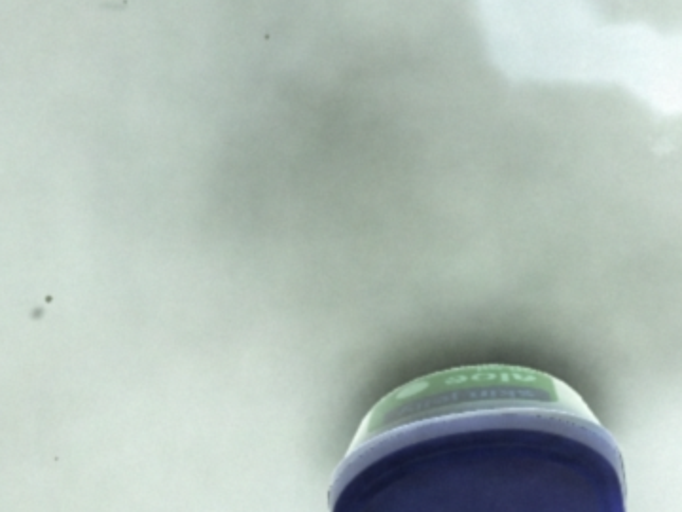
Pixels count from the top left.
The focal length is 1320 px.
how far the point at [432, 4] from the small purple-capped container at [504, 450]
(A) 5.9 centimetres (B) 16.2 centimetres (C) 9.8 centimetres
(C)
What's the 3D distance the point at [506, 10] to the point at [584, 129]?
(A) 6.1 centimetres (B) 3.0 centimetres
(B)
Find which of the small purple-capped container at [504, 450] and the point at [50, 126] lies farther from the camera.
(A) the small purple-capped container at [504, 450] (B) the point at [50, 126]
(B)
